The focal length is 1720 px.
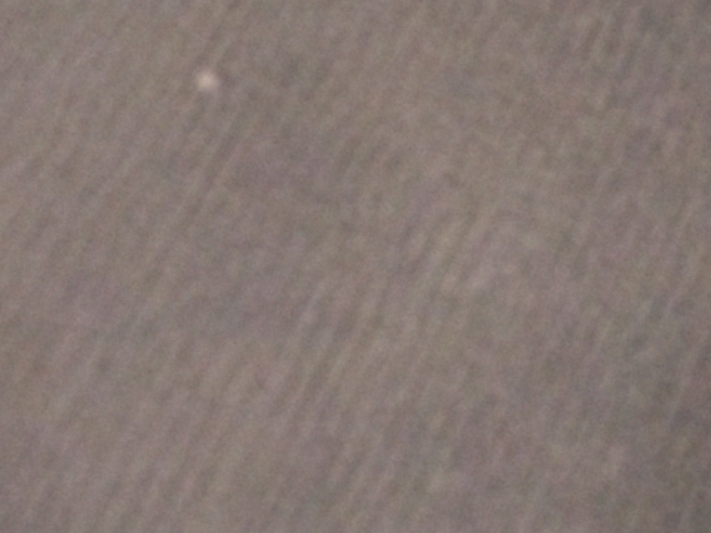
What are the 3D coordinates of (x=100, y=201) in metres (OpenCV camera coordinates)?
(-0.042, -0.011, 0.284)

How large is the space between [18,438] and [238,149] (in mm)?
62

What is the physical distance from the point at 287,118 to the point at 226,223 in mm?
23

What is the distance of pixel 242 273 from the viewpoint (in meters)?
0.283

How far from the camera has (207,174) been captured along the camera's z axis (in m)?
0.289

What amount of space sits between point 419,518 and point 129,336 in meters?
0.055

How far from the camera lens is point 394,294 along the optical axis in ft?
0.935

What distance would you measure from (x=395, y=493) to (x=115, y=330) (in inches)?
2.04

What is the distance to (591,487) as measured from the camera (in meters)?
0.277

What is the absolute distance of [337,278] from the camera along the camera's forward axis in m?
0.285

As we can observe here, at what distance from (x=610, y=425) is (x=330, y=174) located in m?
0.063

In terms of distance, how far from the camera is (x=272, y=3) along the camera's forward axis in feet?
0.994

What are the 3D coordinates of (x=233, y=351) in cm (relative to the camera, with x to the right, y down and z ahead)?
(-2.0, 1.4, 27.7)

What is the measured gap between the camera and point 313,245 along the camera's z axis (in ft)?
0.940

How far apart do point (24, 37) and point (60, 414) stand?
0.067 m

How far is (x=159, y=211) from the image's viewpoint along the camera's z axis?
285 mm

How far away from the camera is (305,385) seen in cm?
27.7

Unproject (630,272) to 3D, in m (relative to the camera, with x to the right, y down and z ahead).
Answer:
(0.047, 0.001, 0.292)
